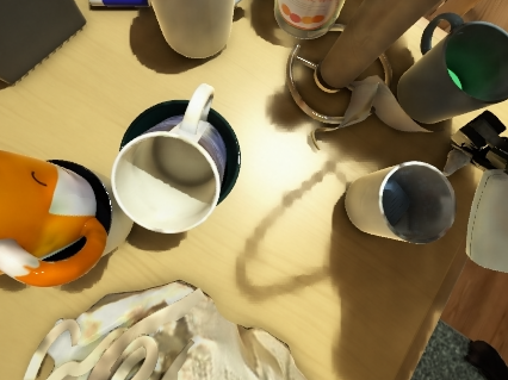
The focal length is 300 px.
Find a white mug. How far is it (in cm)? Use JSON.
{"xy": [191, 151], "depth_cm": 29.5}
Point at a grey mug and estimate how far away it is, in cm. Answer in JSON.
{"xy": [432, 85], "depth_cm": 32.2}
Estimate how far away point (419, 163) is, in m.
0.29
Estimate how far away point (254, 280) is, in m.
0.34
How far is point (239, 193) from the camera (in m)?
0.35
